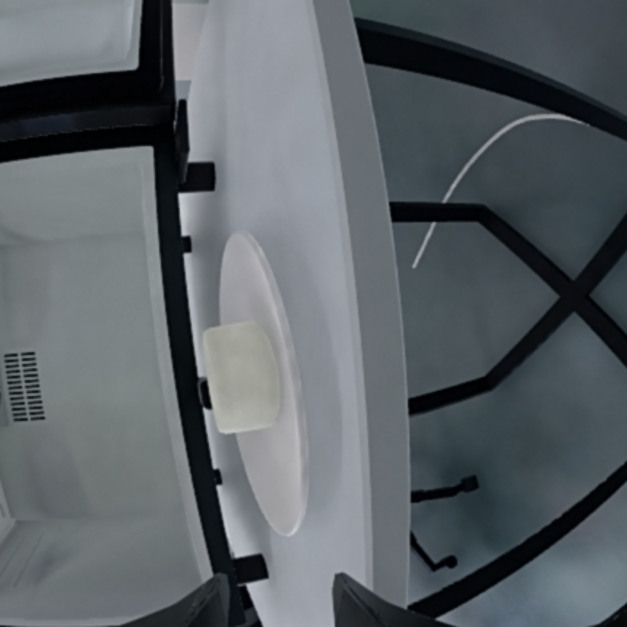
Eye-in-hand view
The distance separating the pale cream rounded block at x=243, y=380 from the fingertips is 89 mm.
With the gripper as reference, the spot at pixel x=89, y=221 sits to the left.
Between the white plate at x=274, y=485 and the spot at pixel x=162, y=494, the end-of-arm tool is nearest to the white plate.
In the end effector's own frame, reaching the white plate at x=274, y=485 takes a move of 4 mm to the left, 47 mm down and 91 mm forward.
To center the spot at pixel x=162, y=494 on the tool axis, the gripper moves 152 mm to the left and 265 mm down.
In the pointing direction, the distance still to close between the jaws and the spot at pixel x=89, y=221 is 342 mm.
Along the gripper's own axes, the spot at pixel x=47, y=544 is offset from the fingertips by 270 mm to the left, 267 mm down and 185 mm forward.
